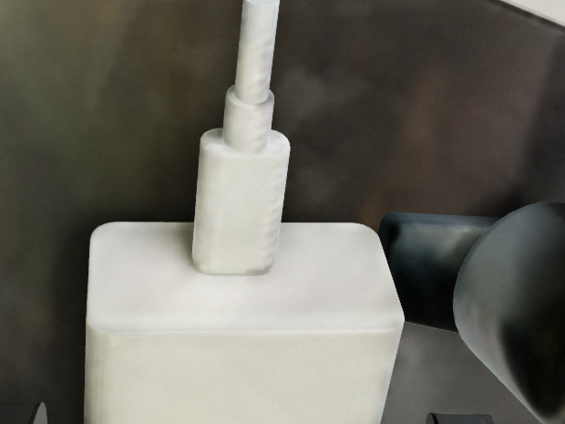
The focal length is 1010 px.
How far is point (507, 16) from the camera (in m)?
0.151
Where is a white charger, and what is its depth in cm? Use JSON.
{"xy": [265, 361], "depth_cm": 11.7}
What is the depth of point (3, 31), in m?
0.128
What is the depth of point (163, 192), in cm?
14.2
